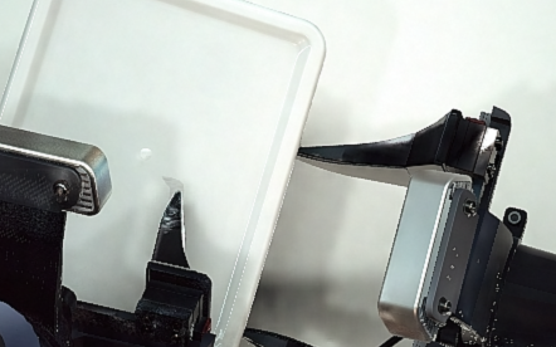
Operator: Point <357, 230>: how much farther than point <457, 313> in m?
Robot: ~0.21 m
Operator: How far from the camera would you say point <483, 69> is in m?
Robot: ~1.46 m
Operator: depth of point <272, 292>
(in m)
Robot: ~1.43 m
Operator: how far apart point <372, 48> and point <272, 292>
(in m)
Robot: ~0.14 m
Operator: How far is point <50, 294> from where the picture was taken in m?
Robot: ~1.16 m
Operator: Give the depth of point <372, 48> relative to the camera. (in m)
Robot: ~1.45 m
